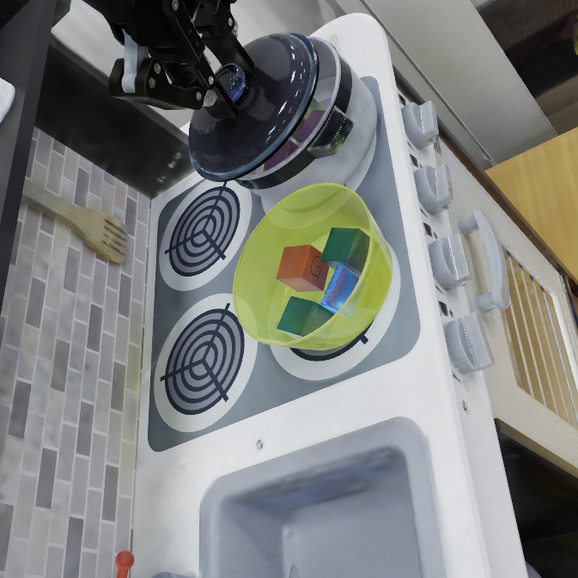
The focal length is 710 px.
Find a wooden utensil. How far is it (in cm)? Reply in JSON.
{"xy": [104, 242], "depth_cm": 63.1}
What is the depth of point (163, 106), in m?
0.441
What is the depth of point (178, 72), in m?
0.455
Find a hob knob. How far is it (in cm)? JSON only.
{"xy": [421, 123], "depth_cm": 59.5}
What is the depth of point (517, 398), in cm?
58.0
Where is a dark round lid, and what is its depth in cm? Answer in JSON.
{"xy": [258, 139], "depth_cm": 47.1}
